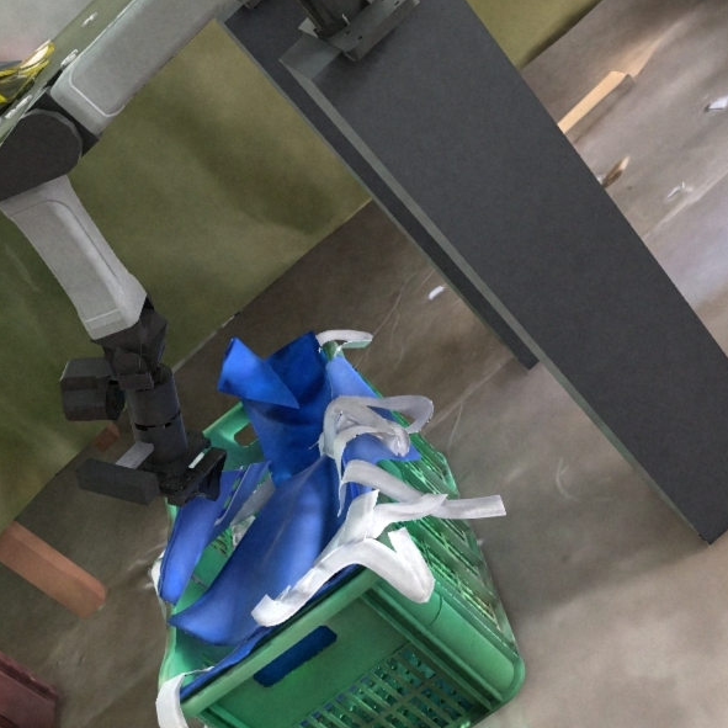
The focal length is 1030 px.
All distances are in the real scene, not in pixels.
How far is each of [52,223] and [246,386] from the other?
1.358 feet

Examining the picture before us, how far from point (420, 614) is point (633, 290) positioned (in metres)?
0.420

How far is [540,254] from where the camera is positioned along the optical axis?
965mm

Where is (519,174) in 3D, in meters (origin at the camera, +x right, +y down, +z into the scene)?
(0.140, -0.171, 0.928)

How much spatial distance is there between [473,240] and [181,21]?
0.320 m

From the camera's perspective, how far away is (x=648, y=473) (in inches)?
43.40

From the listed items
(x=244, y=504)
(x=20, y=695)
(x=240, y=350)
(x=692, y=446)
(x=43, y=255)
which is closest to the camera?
(x=43, y=255)

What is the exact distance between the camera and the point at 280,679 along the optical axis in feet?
3.862

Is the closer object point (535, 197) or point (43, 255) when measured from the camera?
point (535, 197)

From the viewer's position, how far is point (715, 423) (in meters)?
1.100

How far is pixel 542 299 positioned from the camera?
3.231ft

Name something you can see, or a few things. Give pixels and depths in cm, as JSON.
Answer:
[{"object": "blue fabric", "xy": [345, 380], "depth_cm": 137.5}]

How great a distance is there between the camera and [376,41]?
81.8 centimetres

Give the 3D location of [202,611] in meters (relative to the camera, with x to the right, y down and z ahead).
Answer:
(-0.196, 0.301, 1.259)

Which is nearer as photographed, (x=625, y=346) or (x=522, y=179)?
(x=522, y=179)

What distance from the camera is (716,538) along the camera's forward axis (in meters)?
1.165

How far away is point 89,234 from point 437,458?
0.712 m

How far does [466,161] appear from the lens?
910 millimetres
